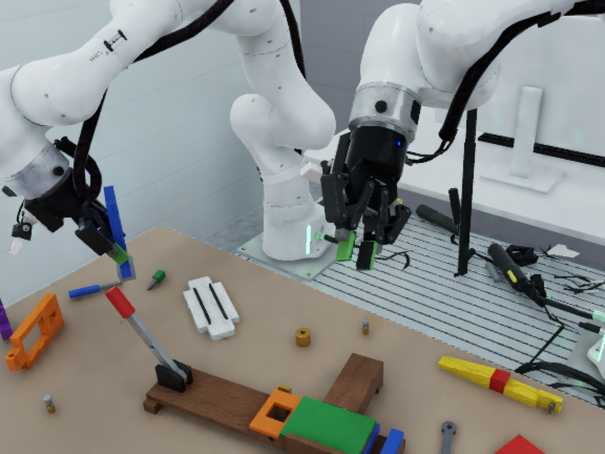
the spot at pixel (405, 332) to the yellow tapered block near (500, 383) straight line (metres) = 0.193
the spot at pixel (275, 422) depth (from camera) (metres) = 0.845
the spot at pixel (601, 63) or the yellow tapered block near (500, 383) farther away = spot at pixel (601, 63)
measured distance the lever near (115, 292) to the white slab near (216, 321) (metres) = 0.246
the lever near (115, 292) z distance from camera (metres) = 0.895
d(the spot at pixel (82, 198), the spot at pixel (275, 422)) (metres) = 0.457
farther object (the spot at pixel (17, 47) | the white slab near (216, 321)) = spot at pixel (17, 47)
